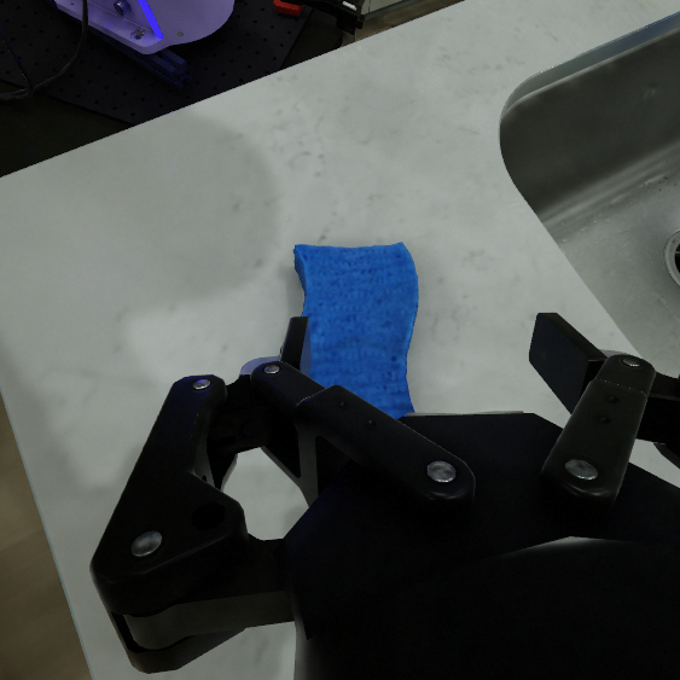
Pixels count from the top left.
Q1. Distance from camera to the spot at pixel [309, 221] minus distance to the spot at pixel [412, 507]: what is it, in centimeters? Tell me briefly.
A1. The spot at pixel [309, 221] is 20.0 cm farther back.

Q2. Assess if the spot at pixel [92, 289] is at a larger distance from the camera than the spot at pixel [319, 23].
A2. no

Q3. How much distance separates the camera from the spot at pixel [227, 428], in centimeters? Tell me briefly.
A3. 11.2 cm, roughly.

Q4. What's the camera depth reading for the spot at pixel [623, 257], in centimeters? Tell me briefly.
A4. Close to 55.0 cm.

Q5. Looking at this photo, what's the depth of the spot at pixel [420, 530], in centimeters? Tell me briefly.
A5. It's about 7.0 cm away.

